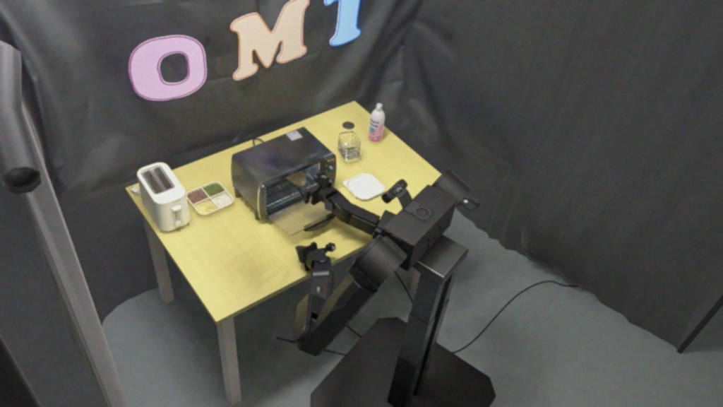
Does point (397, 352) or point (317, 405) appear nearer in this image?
point (317, 405)

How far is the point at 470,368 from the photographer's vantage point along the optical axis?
8.536ft

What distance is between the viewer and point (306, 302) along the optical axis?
6.398 ft

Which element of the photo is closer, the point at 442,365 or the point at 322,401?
the point at 322,401

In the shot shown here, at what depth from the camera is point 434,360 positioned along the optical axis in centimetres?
261.3

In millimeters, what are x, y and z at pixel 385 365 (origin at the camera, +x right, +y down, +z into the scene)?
(104, 693, 2574)

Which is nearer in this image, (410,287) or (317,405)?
(317,405)

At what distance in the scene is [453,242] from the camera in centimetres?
192.1

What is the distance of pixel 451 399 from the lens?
8.164 ft

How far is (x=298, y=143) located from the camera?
248.6cm

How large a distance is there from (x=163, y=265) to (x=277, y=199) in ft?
2.374

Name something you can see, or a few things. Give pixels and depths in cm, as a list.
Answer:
- silver wire basket (349, 156): 271.5 cm
- white plate (363, 181): 266.1 cm
- white divided tray (202, 215): 241.2 cm

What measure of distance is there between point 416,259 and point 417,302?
21.0 centimetres

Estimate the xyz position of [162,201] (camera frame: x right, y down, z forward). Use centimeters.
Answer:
(-73.9, -0.9, 224.0)

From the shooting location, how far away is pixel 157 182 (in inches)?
90.93

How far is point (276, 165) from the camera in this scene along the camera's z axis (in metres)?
2.376

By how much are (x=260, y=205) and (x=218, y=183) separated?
30.9 cm

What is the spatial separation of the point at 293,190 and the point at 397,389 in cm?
91.1
